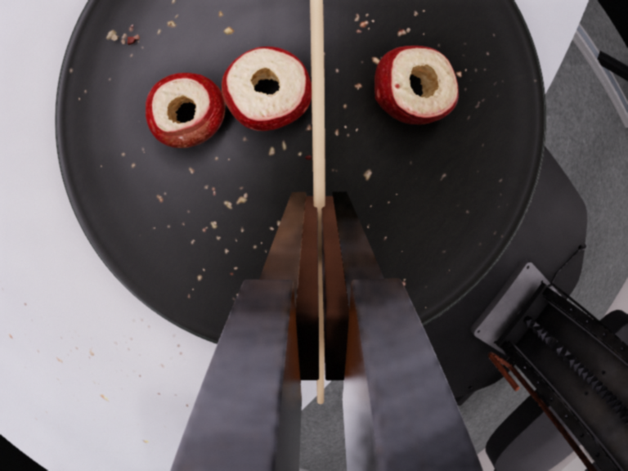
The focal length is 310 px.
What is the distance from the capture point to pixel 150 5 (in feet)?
0.293

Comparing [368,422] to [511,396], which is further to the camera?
[511,396]

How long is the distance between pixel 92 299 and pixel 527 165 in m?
0.226

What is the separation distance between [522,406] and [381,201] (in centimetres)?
64.4

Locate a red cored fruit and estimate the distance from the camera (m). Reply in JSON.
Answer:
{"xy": [280, 70], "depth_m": 0.092}

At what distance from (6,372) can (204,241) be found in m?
0.254

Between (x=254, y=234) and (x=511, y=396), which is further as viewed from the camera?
(x=511, y=396)

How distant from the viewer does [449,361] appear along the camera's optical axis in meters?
0.532

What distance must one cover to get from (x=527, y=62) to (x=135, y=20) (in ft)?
0.538

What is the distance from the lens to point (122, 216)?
0.112m

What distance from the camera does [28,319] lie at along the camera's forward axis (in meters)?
0.142

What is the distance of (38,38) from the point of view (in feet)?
0.313

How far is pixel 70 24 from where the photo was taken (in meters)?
0.097

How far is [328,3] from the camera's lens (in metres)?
0.099

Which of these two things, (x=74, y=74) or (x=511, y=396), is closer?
(x=74, y=74)

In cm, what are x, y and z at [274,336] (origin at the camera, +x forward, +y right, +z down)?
(2.8, -0.4, 1.0)

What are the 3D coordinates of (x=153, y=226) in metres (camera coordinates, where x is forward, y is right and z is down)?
(0.116, -0.066, -0.004)

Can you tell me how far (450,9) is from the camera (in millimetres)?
96
